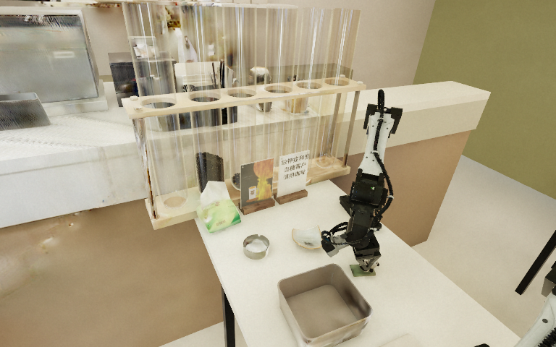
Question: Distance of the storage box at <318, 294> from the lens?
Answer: 0.833 meters.

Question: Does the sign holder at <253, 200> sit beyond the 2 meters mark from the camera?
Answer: No.

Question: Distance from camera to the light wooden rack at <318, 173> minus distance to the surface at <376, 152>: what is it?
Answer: 0.577 meters.

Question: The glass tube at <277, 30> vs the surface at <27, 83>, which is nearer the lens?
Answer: The glass tube at <277, 30>.

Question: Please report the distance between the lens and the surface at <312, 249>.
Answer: 0.982 meters.

